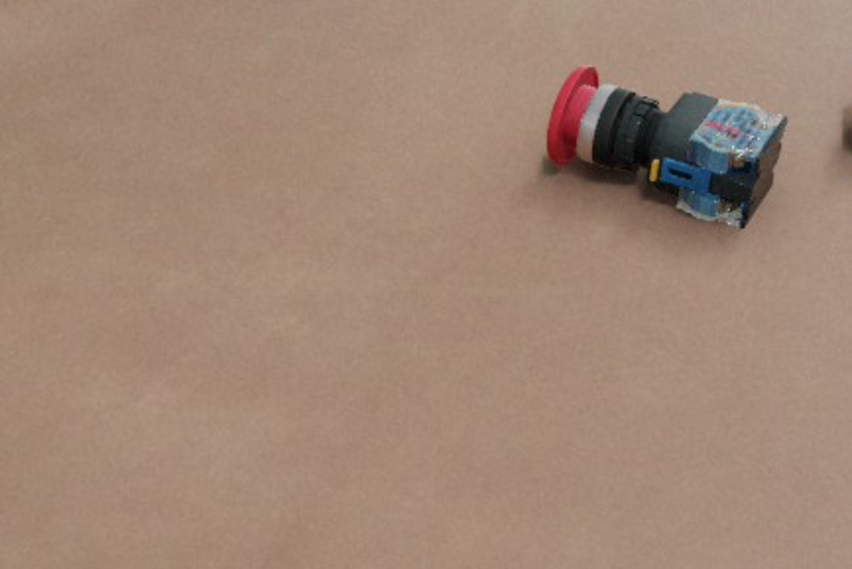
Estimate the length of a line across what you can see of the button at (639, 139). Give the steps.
Real span ≈ 8.1 cm
Opposite edges: (551, 117), (773, 173)
Apparent span = sqrt((773 - 551)^2 + (173 - 117)^2) = 229 px
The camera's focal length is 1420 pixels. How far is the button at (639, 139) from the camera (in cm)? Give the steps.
Depth = focal length * real span / apparent span = 1420 * 8.1 / 229 = 50.2 cm
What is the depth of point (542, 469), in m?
0.403
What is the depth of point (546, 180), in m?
0.530
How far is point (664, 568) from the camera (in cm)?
37.1
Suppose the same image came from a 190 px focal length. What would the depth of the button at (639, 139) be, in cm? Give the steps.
Depth = focal length * real span / apparent span = 190 * 8.1 / 229 = 6.7 cm
